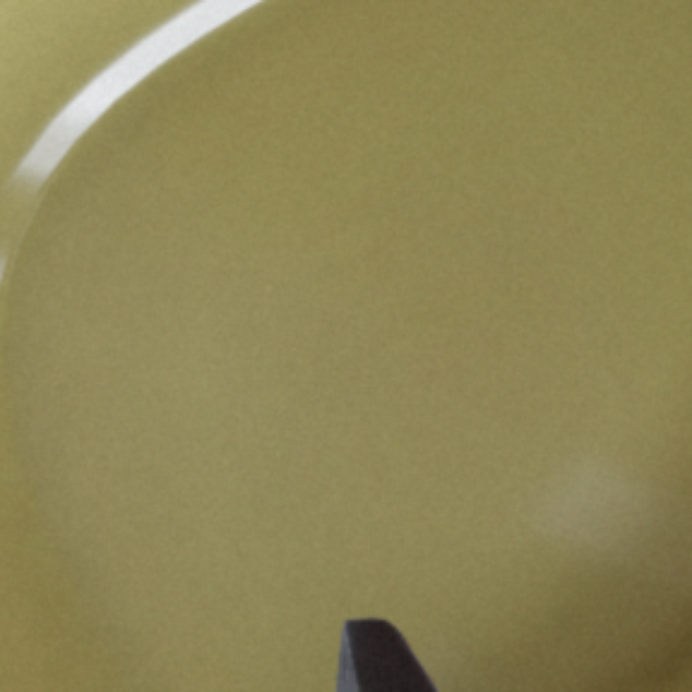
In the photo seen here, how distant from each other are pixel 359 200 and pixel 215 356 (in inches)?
0.93

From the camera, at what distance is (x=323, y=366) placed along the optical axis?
15.8cm

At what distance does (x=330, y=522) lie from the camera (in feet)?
0.532

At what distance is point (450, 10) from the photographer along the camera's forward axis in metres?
0.157

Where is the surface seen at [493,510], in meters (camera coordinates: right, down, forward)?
(0.018, 0.020, 0.173)

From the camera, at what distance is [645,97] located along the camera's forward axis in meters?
0.172

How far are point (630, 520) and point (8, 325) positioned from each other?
87 mm

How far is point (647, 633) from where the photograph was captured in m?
0.189

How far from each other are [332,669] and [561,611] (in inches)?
1.31

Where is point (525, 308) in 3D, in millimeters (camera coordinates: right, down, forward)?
(21, -4, 169)

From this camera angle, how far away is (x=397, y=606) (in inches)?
6.65

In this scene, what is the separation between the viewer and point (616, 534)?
0.600 feet

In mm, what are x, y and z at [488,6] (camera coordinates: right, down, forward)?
(15, -37, 160)

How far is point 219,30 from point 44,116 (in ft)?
0.070

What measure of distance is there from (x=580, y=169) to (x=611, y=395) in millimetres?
29

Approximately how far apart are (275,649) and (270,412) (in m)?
0.029

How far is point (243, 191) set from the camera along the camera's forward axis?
0.150 m

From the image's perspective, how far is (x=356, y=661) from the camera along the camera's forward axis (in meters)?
0.082
